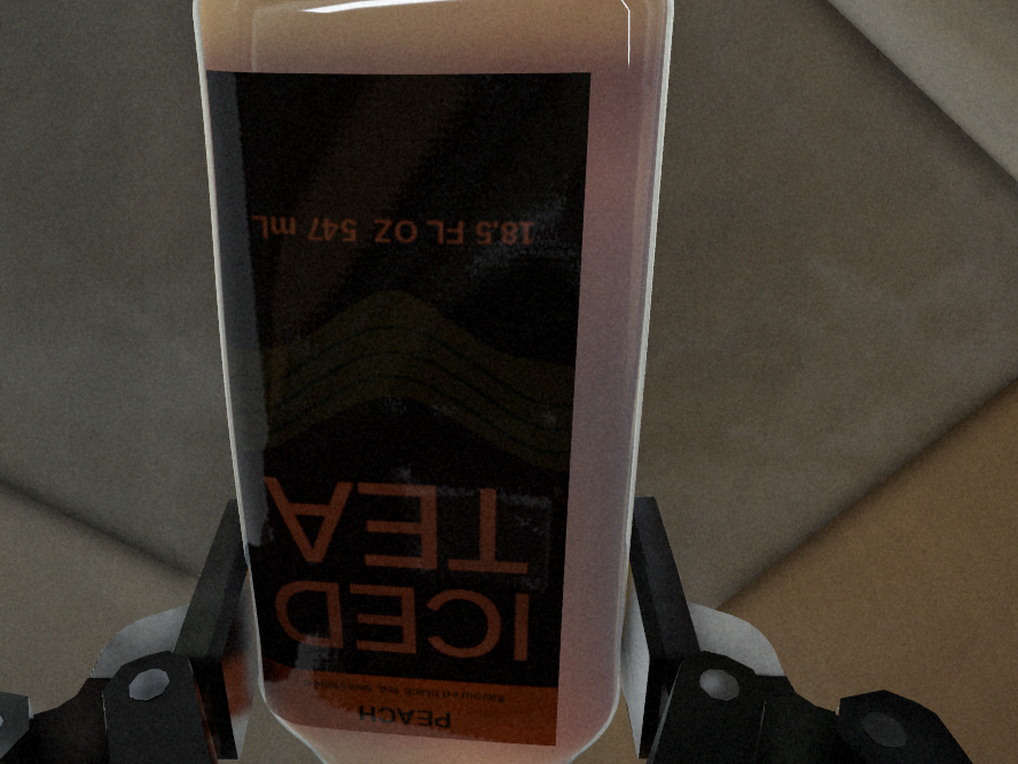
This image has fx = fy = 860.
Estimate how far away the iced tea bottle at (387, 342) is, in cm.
11.9
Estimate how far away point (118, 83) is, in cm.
19.3
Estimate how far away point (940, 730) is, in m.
0.106
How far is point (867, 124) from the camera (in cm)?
19.8
